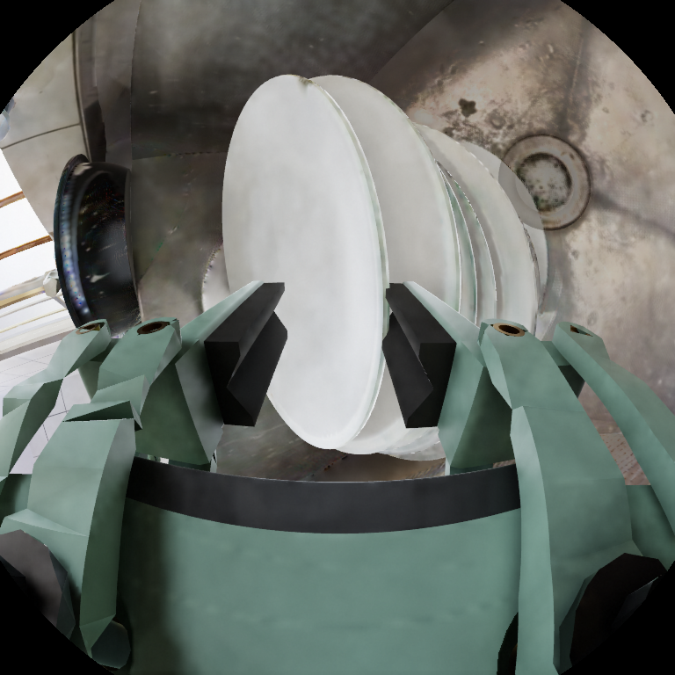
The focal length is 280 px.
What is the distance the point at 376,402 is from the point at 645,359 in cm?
24.0

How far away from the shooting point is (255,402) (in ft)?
0.202

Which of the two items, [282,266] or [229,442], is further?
[229,442]

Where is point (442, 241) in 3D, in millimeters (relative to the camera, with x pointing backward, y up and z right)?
(-88, 33, 36)

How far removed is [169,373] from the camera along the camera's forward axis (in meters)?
0.040

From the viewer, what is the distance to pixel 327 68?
0.237 meters

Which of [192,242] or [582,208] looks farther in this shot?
[192,242]

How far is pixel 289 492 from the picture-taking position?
0.021 meters

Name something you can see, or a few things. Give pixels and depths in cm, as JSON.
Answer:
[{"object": "white plate", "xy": [326, 219], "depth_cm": 13.2}]

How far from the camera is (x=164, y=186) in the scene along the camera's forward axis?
29.0 centimetres

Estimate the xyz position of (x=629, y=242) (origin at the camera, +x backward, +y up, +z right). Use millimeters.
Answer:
(-127, 78, 238)

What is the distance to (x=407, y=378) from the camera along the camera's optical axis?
2.63 inches

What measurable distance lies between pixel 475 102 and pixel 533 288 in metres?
0.244

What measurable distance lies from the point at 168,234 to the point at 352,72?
0.322 meters

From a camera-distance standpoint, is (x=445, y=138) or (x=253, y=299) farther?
(x=445, y=138)

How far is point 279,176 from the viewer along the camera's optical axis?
0.549ft

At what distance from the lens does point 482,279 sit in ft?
0.378

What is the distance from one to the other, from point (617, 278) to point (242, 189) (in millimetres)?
347
